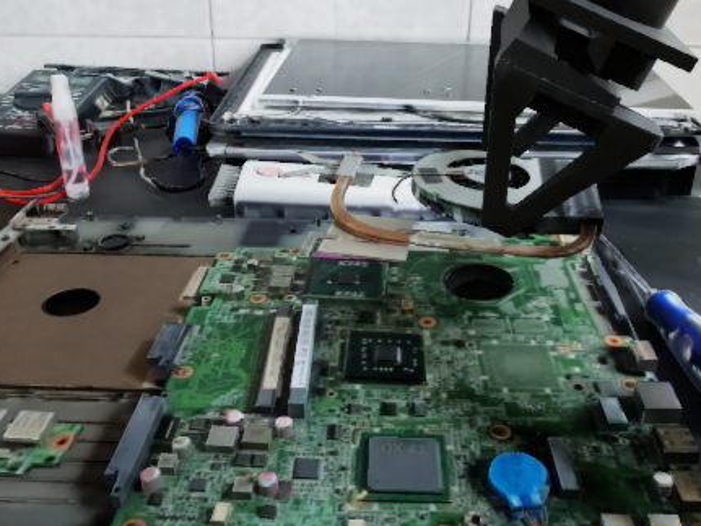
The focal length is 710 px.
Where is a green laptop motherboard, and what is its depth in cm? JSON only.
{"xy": [308, 427], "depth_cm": 26.6}
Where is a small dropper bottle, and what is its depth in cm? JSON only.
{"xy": [72, 188], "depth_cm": 47.6}
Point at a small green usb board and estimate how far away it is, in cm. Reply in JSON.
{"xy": [36, 447], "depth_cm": 25.7}
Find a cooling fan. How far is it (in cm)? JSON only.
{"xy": [441, 178], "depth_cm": 34.0}
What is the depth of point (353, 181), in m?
0.341
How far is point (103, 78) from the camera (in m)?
0.631
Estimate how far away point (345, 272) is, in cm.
35.9
